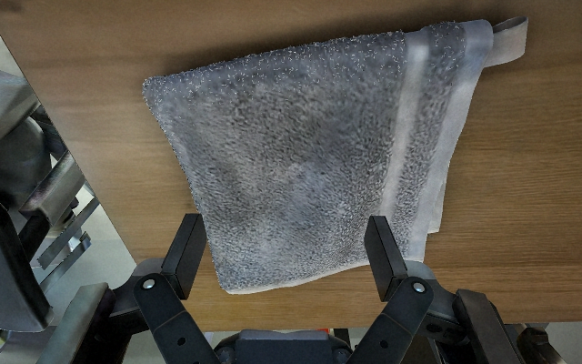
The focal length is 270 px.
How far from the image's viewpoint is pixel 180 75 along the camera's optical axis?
13.8cm

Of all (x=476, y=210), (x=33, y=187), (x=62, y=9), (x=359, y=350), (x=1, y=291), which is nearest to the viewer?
(x=359, y=350)

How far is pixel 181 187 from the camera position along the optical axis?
20.5 cm

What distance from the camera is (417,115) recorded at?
145 mm

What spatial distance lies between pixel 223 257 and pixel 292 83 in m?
0.14

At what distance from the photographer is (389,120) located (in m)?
0.15

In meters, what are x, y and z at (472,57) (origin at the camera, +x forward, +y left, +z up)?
(0.128, -0.085, 0.058)

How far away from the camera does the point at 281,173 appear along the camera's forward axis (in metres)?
0.17

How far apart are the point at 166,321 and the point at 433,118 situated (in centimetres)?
15.3

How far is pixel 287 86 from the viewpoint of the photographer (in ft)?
0.46

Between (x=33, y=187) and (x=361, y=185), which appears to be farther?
(x=33, y=187)

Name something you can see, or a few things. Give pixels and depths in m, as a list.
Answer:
- gray towel [275, 181]: 0.177 m

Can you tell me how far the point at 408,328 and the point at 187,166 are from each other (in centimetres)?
13.9

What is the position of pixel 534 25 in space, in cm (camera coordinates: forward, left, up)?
(14.4, -12.8, 8.2)

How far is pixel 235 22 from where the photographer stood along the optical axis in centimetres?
14.3

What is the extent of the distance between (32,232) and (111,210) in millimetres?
334

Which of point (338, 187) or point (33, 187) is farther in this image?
point (33, 187)

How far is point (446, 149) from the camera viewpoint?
161mm
